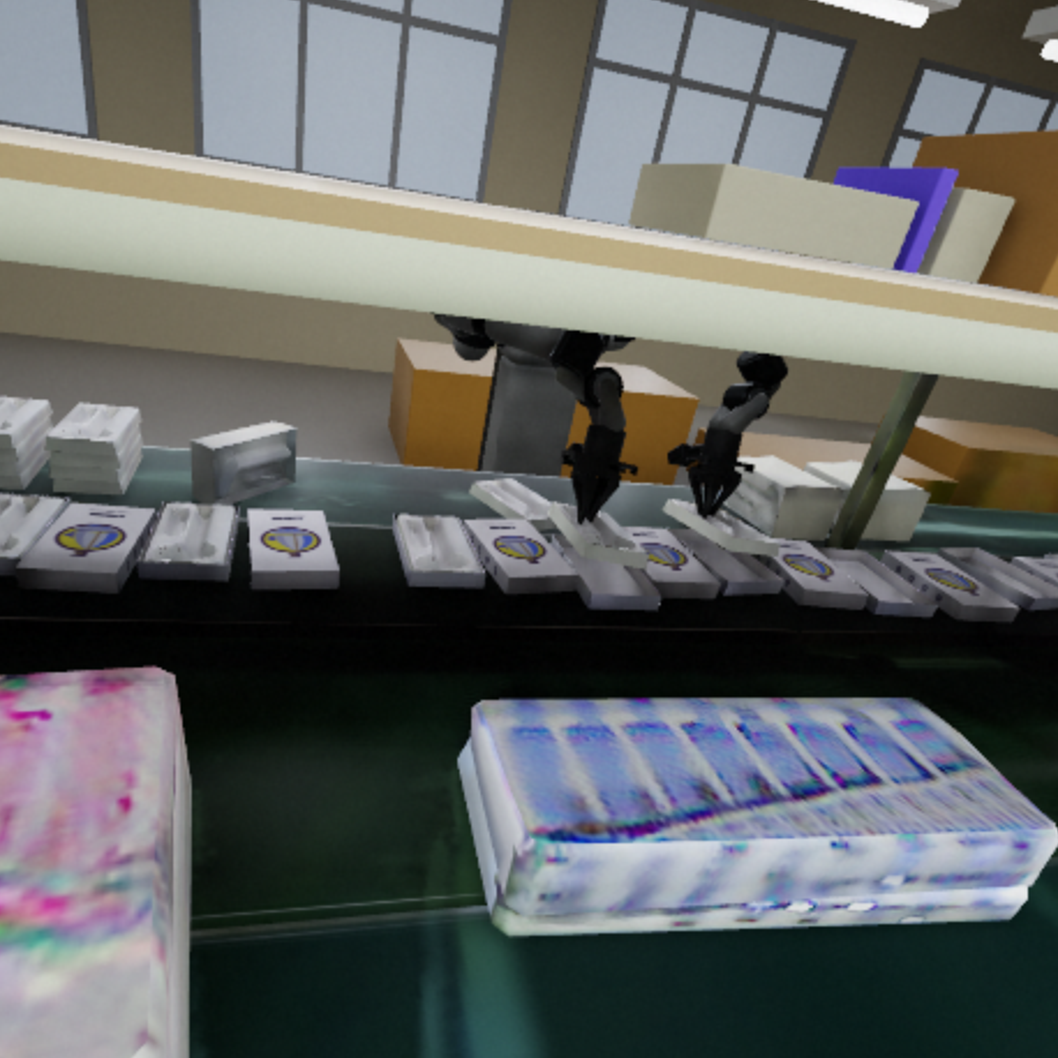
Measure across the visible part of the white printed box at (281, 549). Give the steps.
Actual span ≈ 11.0 cm
Edge pixels: (250, 549), (334, 549)
Apparent span = 334 - 250 = 84 px
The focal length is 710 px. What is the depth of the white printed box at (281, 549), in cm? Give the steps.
Distance from the camera = focal length * actual span / apparent span = 710 * 11.0 / 84 = 93.0 cm
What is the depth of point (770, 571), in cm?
113.7
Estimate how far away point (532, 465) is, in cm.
156.8
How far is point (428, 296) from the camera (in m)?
0.304
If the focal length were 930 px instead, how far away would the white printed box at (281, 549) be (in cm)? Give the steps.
Distance from the camera = focal length * actual span / apparent span = 930 * 11.0 / 84 = 121.8 cm
